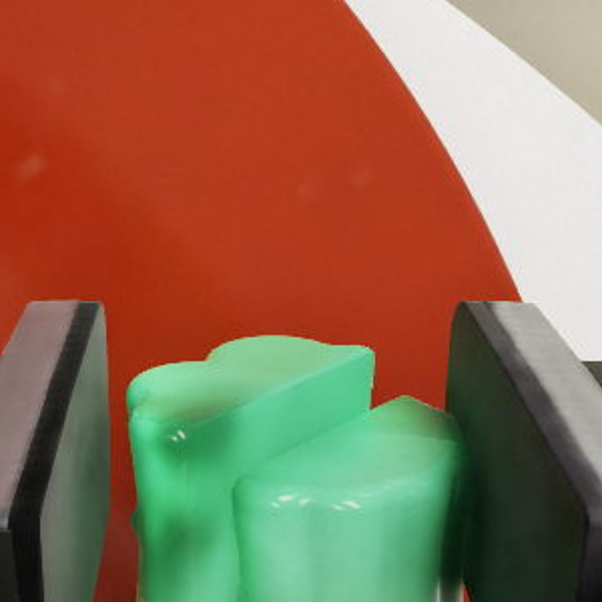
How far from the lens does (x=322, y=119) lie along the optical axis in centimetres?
13.8

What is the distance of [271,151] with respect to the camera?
13.6 centimetres

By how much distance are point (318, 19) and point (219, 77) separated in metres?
0.015

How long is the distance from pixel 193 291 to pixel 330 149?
27 millimetres

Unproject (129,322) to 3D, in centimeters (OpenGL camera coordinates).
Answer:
(-2.3, -0.3, -13.7)

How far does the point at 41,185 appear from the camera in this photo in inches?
5.09

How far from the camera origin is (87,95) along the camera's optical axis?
127mm

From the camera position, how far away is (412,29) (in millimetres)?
187

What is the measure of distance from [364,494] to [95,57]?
0.074 m

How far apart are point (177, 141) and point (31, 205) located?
2.1 cm

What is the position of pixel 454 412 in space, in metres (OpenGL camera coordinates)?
(0.013, -0.010, -0.092)

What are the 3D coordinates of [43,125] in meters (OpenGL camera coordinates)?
(-0.032, 0.022, -0.126)

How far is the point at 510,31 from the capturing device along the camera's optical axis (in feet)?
4.393

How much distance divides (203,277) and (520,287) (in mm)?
78

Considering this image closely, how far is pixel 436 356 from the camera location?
14.5 centimetres

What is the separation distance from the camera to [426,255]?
144 mm

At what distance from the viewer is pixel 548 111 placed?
20.6 centimetres
